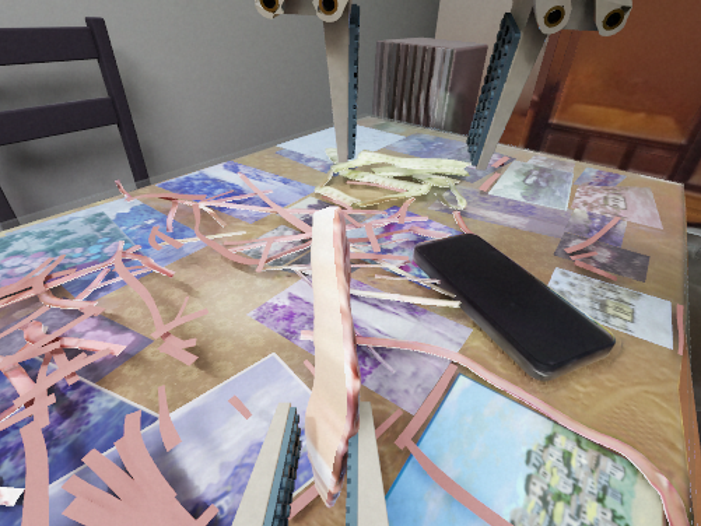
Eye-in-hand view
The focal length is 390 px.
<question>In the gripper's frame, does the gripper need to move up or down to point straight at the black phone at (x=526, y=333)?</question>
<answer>down</answer>
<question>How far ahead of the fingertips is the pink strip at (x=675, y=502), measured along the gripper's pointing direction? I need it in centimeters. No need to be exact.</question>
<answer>4 centimeters</answer>
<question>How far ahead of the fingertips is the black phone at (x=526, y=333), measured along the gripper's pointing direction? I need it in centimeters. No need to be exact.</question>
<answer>15 centimeters</answer>
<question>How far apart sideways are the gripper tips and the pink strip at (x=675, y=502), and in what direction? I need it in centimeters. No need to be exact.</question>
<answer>18 centimeters right</answer>
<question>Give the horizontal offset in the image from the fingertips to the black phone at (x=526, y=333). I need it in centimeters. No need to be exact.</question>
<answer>14 centimeters right</answer>
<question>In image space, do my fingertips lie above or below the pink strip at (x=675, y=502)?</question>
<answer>above</answer>
